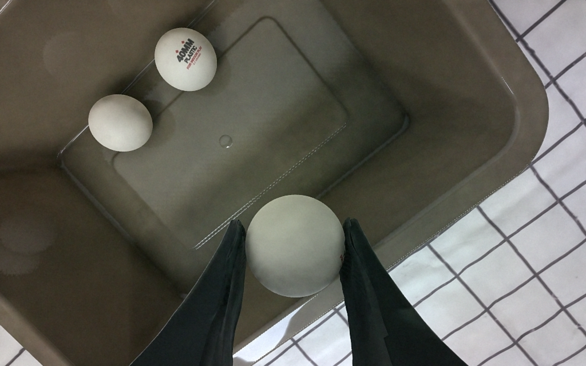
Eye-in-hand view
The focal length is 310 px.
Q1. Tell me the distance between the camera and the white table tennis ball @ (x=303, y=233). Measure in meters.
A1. Maybe 0.106 m.

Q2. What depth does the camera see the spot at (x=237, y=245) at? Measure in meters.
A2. The camera is 0.112 m from the spot at (x=237, y=245).

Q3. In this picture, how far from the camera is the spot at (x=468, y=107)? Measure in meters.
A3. I'd estimate 0.169 m.

